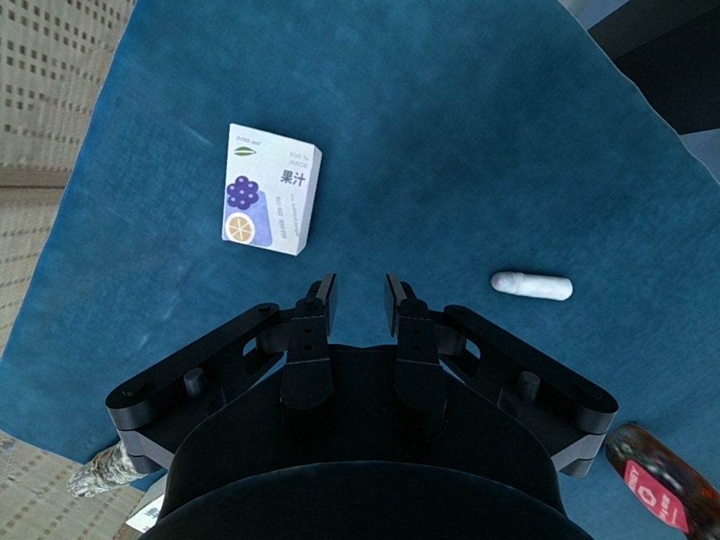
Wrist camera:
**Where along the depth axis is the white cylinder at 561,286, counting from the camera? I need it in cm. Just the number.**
24.3

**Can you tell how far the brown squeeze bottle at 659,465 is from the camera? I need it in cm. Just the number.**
27.4

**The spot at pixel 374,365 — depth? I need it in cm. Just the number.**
7.7

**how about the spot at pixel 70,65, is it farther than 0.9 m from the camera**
No

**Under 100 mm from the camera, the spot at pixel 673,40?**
No

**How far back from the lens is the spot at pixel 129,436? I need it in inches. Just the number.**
2.5

